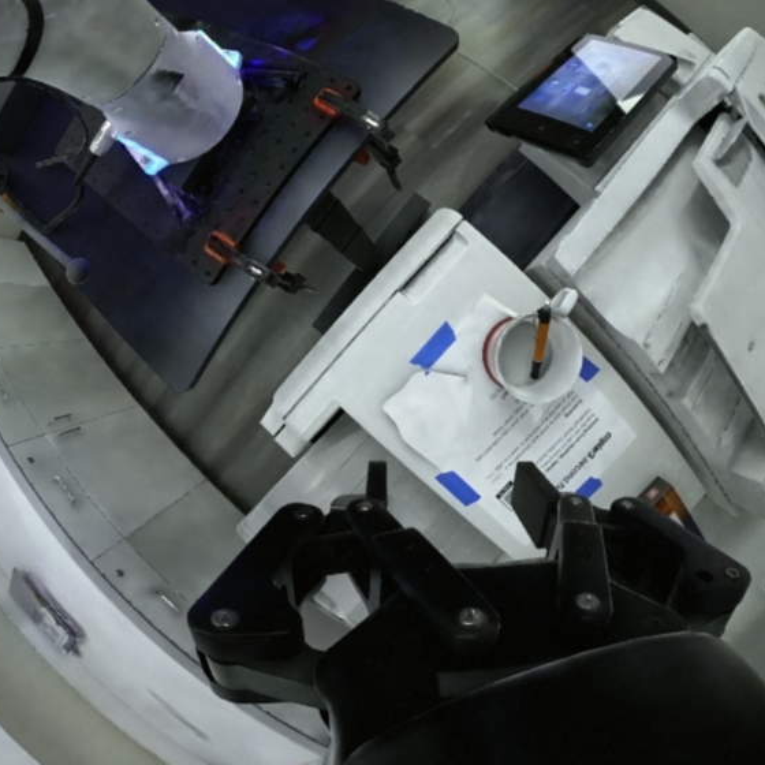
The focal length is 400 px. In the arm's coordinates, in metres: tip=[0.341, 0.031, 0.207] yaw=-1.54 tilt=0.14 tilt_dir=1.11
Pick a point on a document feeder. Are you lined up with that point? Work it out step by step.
Document feeder: at (685, 288)
Where the gripper would land: (436, 384)
Gap right in the picture: about 0.313 m
Gap up in the picture: about 0.135 m
Picture right, in the arm's axes = (cos(yaw), sin(yaw)) = (cos(-1.54), sin(-1.54)) = (0.031, -1.000)
Picture up, in the arm's axes = (-sin(yaw), cos(yaw)) = (1.000, 0.031)
Move = gap right * picture right + gap up * picture up = 0.313 * (0.031, -1.000) + 0.135 * (1.000, 0.031) = (0.145, -0.309) m
Goal = tip + move = (0.341, 0.031) + (0.145, -0.309) = (0.486, -0.278) m
Length of the move = sqrt(0.145^2 + (-0.309)^2) = 0.341 m
Lined up (within 0.02 m)? 0.341 >= 0.02, so no
